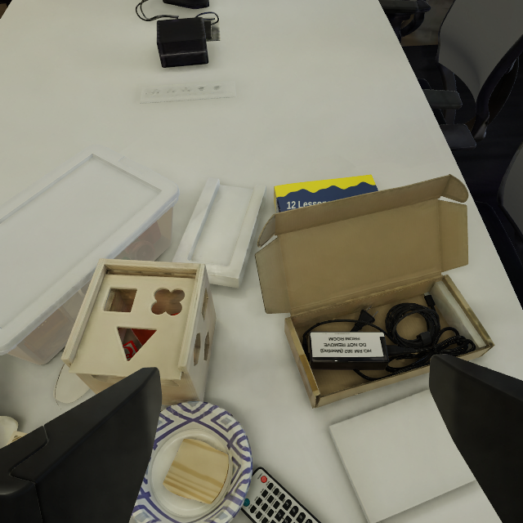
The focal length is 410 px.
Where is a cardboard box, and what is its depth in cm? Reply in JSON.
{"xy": [311, 278], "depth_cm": 58.3}
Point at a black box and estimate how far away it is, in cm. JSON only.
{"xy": [184, 46], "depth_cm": 103.6}
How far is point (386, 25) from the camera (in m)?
1.190
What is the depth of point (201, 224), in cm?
71.7
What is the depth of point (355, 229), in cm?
57.5
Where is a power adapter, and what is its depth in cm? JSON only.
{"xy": [343, 347], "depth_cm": 56.9}
